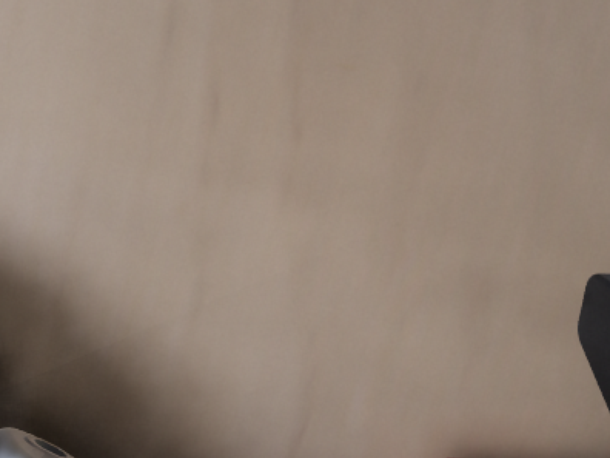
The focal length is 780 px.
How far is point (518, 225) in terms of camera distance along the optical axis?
19.7cm

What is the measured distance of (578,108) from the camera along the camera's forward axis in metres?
0.190

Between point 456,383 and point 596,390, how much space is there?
0.116 feet

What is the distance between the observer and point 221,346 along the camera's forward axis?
0.206m

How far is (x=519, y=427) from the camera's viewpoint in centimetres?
21.2

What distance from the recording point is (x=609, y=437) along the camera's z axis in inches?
8.38

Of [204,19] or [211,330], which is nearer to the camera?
[204,19]

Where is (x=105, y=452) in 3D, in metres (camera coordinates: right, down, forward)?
(-0.055, 0.061, 0.215)

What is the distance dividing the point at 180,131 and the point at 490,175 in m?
0.076

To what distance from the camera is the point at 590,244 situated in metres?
0.199

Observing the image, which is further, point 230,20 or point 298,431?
point 298,431

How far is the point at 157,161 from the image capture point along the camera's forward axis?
0.193 metres

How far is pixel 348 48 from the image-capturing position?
0.185 m

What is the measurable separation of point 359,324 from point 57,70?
0.100 metres

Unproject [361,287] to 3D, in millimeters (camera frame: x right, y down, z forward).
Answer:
(14, 15, 202)

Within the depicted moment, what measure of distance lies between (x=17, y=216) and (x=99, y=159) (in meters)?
0.027

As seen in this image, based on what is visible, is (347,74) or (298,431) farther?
(298,431)

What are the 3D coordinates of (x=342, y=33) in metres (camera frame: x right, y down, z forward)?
(0.009, -0.046, 0.185)

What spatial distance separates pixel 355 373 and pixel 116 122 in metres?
0.089

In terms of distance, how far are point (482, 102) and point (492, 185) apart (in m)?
0.021

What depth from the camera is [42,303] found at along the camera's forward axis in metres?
0.203
